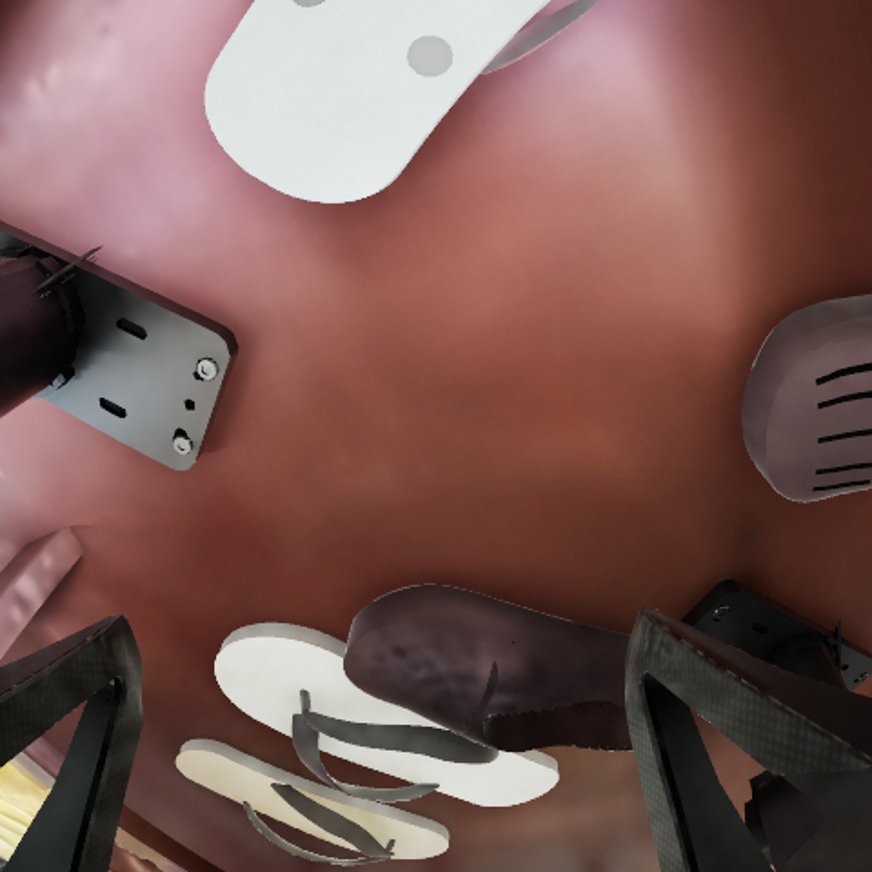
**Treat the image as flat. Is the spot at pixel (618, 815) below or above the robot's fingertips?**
Below

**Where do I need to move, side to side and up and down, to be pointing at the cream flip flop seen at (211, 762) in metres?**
Left: 0.136 m, down: 0.302 m

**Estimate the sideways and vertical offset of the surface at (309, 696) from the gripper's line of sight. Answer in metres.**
Left: 0.043 m, down: 0.182 m

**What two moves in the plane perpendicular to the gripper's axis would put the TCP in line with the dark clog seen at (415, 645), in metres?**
Right: 0.015 m, down: 0.104 m

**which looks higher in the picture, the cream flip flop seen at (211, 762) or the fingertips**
The fingertips

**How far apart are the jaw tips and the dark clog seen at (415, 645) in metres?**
About 0.153 m

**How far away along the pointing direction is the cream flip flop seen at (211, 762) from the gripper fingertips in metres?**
About 0.173 m

